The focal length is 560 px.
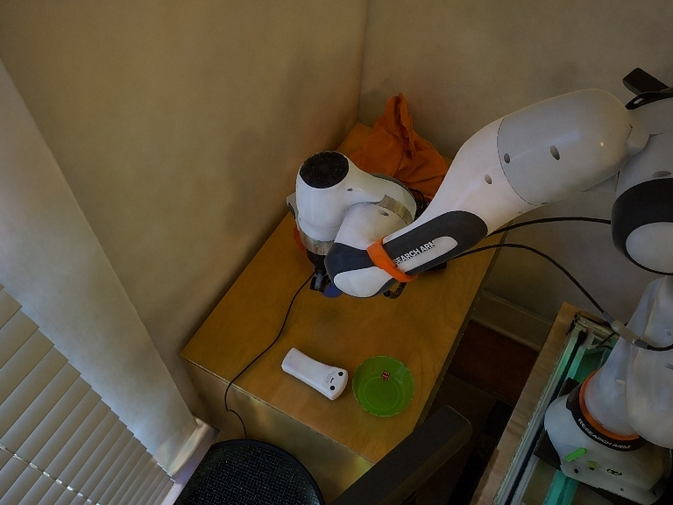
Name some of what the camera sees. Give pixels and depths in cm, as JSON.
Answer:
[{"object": "green bowl", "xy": [371, 392], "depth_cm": 109.9}]

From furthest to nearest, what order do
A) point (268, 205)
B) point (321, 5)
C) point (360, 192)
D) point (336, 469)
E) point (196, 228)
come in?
point (268, 205)
point (336, 469)
point (321, 5)
point (196, 228)
point (360, 192)

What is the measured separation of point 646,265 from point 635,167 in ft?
0.309

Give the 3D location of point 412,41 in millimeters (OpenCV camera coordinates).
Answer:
(185, -514, 1356)

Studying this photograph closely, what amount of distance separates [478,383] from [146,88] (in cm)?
155.2

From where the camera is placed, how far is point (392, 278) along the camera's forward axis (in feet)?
2.424

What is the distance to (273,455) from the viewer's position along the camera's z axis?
1303 mm

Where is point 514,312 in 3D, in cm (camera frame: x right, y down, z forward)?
(61.6, 20.7, 191.8)

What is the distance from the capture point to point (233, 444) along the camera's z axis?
1.319 meters

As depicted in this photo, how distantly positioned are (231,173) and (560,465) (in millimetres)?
810

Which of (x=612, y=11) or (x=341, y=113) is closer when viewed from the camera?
(x=612, y=11)

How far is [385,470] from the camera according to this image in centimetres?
51.6

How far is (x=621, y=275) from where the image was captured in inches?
61.93

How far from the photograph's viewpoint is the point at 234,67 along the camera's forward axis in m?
0.918

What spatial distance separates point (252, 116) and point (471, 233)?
565mm

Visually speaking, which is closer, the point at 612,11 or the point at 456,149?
the point at 612,11

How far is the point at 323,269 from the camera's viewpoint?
967 mm

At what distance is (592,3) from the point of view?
1091 mm
